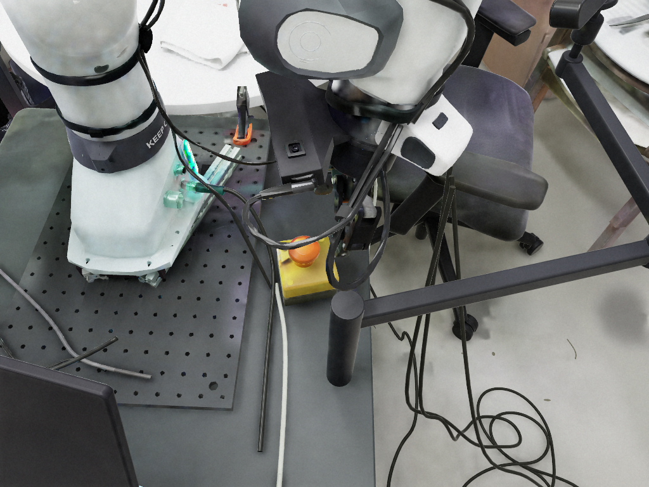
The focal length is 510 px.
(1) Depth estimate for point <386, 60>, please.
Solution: The estimated depth of point <386, 60> from the camera is 0.372 metres.
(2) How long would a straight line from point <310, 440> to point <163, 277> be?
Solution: In the real scene, point <310, 440> and point <163, 277> are separated by 0.284 metres, point to point.
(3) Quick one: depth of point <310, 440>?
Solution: The distance between the lens and point <310, 440> is 0.582 metres.
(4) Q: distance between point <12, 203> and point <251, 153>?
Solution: Going straight from point <12, 203> to point <251, 153> covers 0.366 metres.
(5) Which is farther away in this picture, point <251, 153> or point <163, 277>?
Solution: Of point <251, 153> and point <163, 277>, the more distant from the viewpoint is point <251, 153>.
